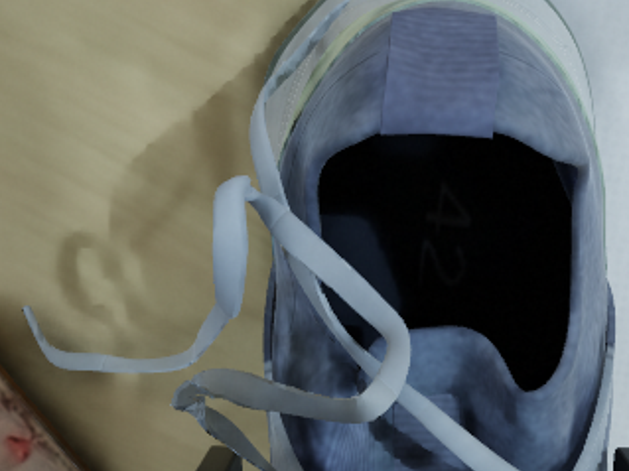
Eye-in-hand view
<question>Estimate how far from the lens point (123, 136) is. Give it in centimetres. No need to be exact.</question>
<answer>26 centimetres.</answer>
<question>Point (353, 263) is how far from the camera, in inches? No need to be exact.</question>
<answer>9 inches.</answer>
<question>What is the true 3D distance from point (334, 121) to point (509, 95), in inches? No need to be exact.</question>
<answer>1 inch.</answer>
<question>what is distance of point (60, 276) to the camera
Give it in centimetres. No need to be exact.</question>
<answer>27 centimetres.</answer>
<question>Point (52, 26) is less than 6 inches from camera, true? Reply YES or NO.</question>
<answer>NO.</answer>
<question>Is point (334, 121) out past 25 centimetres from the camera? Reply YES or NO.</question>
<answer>NO.</answer>
